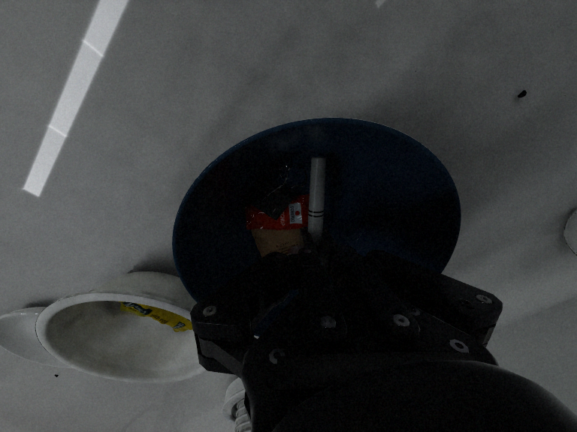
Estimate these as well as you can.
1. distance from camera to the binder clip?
0.163 m
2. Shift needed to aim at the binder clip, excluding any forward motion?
Left 0.046 m; up 0.035 m
